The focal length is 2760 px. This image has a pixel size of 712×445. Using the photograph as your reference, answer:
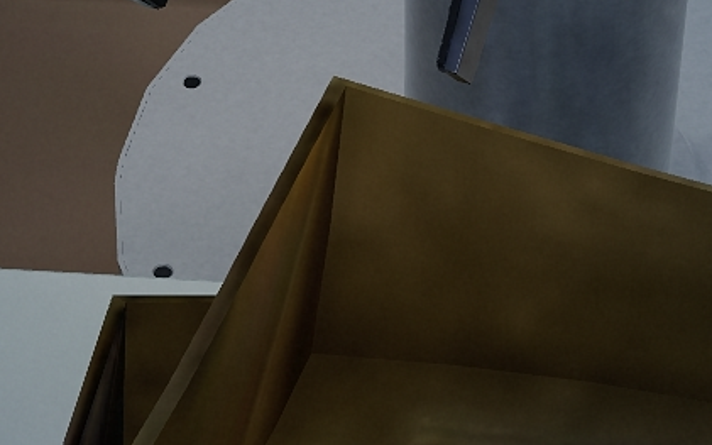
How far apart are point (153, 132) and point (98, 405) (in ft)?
2.748

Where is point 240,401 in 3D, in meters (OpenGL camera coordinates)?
(-0.033, -0.052, -0.805)

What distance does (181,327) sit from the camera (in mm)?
894

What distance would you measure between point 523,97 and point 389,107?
0.694m

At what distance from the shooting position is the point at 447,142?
812mm

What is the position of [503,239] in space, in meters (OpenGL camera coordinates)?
(0.044, -0.005, -0.824)

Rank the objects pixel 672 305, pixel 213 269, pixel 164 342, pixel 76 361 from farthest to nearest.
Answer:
pixel 213 269 → pixel 76 361 → pixel 164 342 → pixel 672 305

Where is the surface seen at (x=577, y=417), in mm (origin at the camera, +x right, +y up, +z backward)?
(67, -58, -829)

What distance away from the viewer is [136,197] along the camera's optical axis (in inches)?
65.42

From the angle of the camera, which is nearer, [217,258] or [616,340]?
[616,340]

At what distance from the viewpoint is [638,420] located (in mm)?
825

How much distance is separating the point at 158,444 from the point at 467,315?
14.2 centimetres

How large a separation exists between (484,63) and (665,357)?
67.7 centimetres

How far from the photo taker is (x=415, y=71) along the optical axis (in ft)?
5.096

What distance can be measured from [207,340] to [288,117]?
0.959 meters

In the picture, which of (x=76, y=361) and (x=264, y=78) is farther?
(x=264, y=78)

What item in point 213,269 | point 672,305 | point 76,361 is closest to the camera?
point 672,305

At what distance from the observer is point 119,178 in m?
1.673

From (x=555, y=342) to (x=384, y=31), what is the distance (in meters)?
0.937

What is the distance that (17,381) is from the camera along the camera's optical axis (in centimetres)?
98.5

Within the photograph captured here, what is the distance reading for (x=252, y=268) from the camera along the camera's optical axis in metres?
0.773

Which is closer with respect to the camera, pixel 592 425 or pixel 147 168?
pixel 592 425

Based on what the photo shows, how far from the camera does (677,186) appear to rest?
0.792 m
